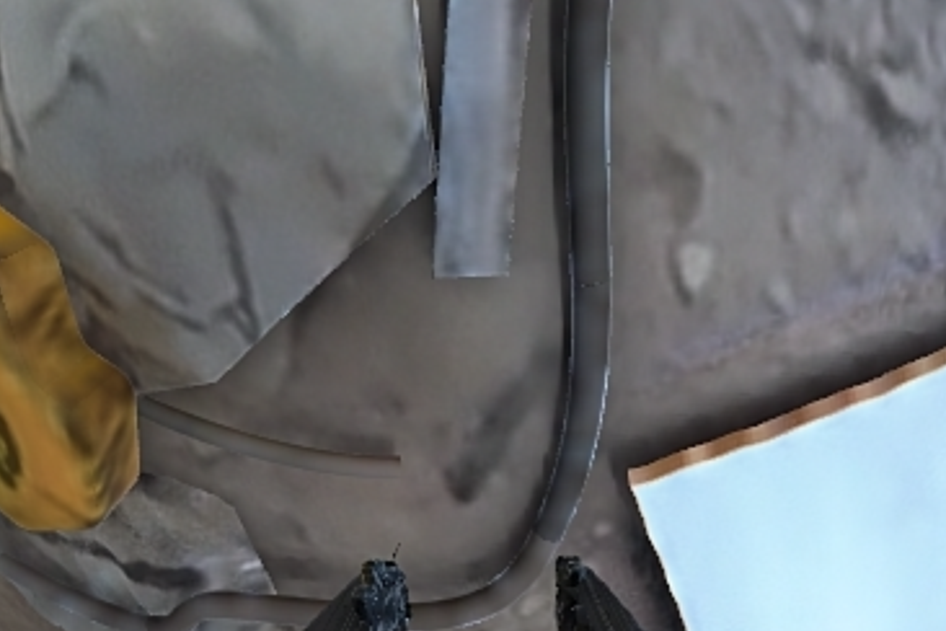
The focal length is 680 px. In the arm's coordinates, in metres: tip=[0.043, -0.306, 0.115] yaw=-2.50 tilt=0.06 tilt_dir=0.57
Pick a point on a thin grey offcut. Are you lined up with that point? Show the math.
Thin grey offcut: at (471, 151)
Spot straight below the gripper: (508, 341)
Gap right in the image ≈ -0.008 m
Gap up in the image ≈ 0.050 m
Image right, in the arm's axes = (cos(yaw), sin(yaw)) = (cos(-2.50), sin(-2.50)) = (-0.801, -0.598)
Image up, in the arm's axes = (-sin(yaw), cos(yaw)) = (0.598, -0.801)
Move = gap right * image right + gap up * image up = -0.008 * (-0.801, -0.598) + 0.050 * (0.598, -0.801) = (0.036, -0.035) m
New position = tip + move = (0.043, -0.306) + (0.036, -0.035) = (0.079, -0.341) m
Distance to move = sqrt(0.036^2 + (-0.035)^2) = 0.050 m
Lined up (within 0.02 m)? 0.050 >= 0.02, so no
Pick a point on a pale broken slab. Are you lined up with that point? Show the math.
Pale broken slab: at (192, 3)
Spot straight below the gripper: (508, 341)
Gap right in the image ≈ -0.073 m
Gap up in the image ≈ 0.087 m
Image right, in the arm's axes = (cos(yaw), sin(yaw)) = (cos(-2.50), sin(-2.50)) = (-0.801, -0.598)
Image up, in the arm's axes = (-sin(yaw), cos(yaw)) = (0.598, -0.801)
Move = gap right * image right + gap up * image up = -0.073 * (-0.801, -0.598) + 0.087 * (0.598, -0.801) = (0.110, -0.026) m
New position = tip + move = (0.043, -0.306) + (0.110, -0.026) = (0.153, -0.332) m
Distance to move = sqrt(0.110^2 + (-0.026)^2) = 0.113 m
Lined up (within 0.02 m)? 0.113 >= 0.02, so no
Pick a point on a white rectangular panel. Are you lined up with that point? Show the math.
White rectangular panel: at (799, 541)
Spot straight below the gripper: (508, 341)
Gap right in the image ≈ 0.085 m
Gap up in the image ≈ -0.052 m
Image right, in the arm's axes = (cos(yaw), sin(yaw)) = (cos(-2.50), sin(-2.50)) = (-0.801, -0.598)
Image up, in the arm's axes = (-sin(yaw), cos(yaw)) = (0.598, -0.801)
Move = gap right * image right + gap up * image up = 0.085 * (-0.801, -0.598) + (-0.052) * (0.598, -0.801) = (-0.099, -0.009) m
New position = tip + move = (0.043, -0.306) + (-0.099, -0.009) = (-0.056, -0.315) m
Distance to move = sqrt((-0.099)^2 + (-0.009)^2) = 0.099 m
Lined up (within 0.02 m)? 0.099 >= 0.02, so no
